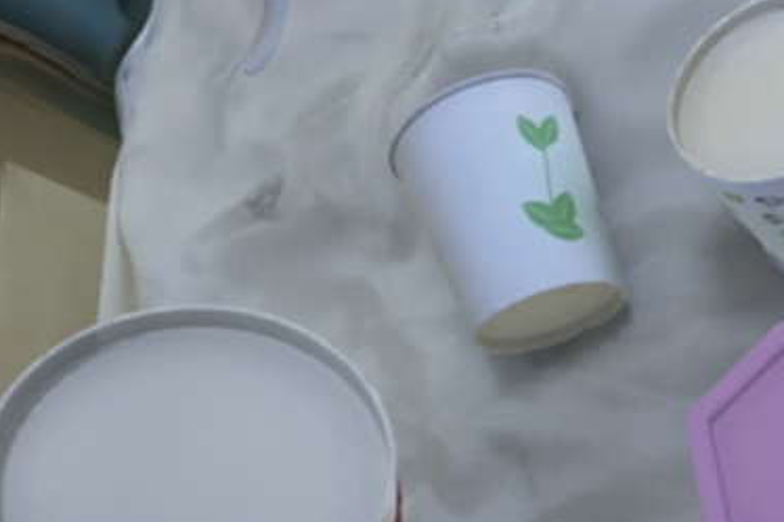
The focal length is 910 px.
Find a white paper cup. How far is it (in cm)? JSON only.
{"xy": [537, 267], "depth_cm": 29.4}
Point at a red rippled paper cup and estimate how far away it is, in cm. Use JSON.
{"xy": [103, 514], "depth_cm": 13.5}
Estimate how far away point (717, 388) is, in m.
0.19
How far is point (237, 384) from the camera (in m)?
0.15
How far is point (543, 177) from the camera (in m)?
0.30
